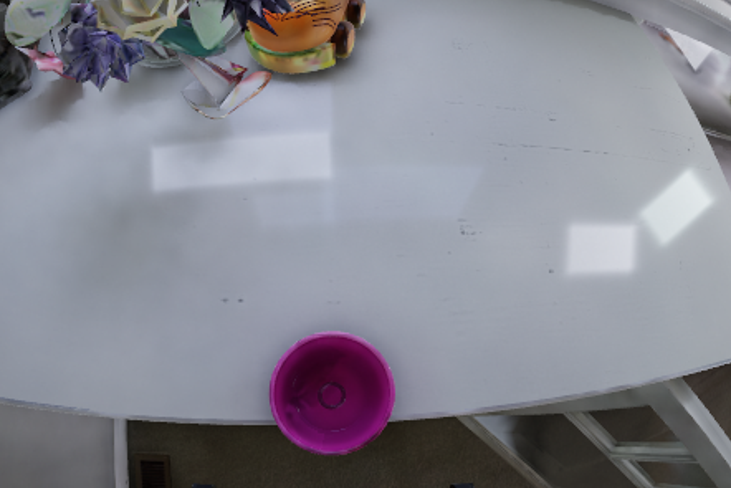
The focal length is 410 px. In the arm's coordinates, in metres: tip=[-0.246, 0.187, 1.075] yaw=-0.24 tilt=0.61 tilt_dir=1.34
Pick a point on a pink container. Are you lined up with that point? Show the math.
Pink container: pixel (331, 406)
Going straight down, the gripper lands at: (331, 421)
Gap right in the image ~ -0.002 m
Gap up in the image ~ 0.032 m
Image right, in the arm's axes = (cos(yaw), sin(yaw)) = (cos(-0.24), sin(-0.24)) = (0.971, -0.238)
Image up, in the arm's axes = (-sin(yaw), cos(yaw)) = (0.238, 0.971)
Move = gap right * image right + gap up * image up = -0.002 * (0.971, -0.238) + 0.032 * (0.238, 0.971) = (0.006, 0.032) m
Target = tip + move = (-0.246, 0.187) + (0.006, 0.032) = (-0.240, 0.219) m
Distance to move = sqrt(0.006**2 + 0.032**2) = 0.033 m
Lined up (within 0.02 m)? 0.033 >= 0.02, so no
